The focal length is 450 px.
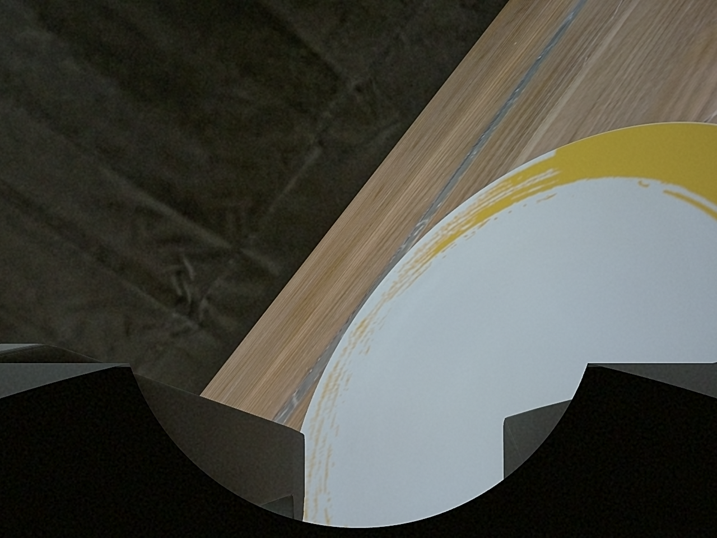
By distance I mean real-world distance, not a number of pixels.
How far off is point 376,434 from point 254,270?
1.335 feet

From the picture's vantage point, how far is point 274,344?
0.486 meters

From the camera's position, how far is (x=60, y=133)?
0.513 m

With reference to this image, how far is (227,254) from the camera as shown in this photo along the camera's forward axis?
0.594 m

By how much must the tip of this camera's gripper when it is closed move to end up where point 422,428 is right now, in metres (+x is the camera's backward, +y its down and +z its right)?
(-0.127, 0.038, 0.022)

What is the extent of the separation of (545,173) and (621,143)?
0.152ft

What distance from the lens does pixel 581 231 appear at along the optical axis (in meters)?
0.222

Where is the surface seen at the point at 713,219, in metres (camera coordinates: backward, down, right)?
(-0.165, -0.018, 0.129)

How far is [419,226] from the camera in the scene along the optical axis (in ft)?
1.281

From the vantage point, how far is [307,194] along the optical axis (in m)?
0.629

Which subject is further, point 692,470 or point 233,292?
point 233,292

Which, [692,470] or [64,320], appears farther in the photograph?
[64,320]

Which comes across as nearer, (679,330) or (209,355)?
(679,330)

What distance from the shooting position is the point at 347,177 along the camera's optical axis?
651mm

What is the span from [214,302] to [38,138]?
0.267 metres

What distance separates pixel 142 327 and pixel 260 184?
0.762 ft

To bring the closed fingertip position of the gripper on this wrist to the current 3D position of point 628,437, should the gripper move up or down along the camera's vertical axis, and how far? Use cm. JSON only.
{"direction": "up", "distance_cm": 3.2}

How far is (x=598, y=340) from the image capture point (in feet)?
0.569

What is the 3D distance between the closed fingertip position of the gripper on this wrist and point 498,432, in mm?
107

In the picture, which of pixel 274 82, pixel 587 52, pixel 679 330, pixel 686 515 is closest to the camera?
pixel 686 515

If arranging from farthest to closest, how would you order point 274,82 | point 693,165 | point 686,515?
point 274,82, point 693,165, point 686,515

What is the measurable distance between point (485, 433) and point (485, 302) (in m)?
0.078

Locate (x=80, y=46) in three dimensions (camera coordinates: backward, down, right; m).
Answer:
(-0.528, -0.259, -0.323)

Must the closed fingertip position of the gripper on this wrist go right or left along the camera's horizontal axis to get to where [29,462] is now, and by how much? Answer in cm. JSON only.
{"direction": "left", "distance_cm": 2.0}

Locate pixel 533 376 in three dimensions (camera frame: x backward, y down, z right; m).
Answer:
(-0.186, 0.044, 0.072)

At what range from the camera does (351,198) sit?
65.2cm

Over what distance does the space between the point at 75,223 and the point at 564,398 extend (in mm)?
543
